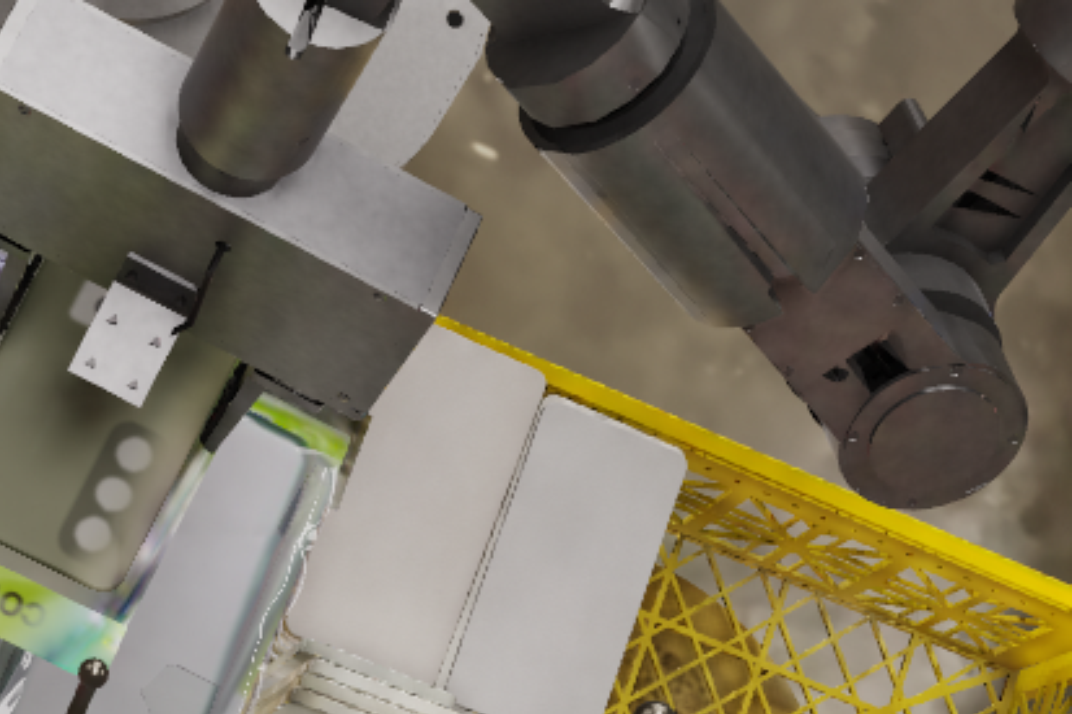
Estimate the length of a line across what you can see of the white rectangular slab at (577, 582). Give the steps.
Physical size ≈ 7.3 cm
Edges: (490, 552), (640, 604)
Size in the image = √((640 − 490)² + (604 − 552)²) = 159 px
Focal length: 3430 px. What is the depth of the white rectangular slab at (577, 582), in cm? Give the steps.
Distance from the camera = focal length × physical size ÷ size in the image = 3430 × 7.3 ÷ 159 = 157.5 cm
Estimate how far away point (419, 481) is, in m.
1.54
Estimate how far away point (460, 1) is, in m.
2.19
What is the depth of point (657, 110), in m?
1.02
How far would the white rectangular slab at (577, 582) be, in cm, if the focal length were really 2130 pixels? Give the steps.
Distance from the camera = focal length × physical size ÷ size in the image = 2130 × 7.3 ÷ 159 = 97.8 cm
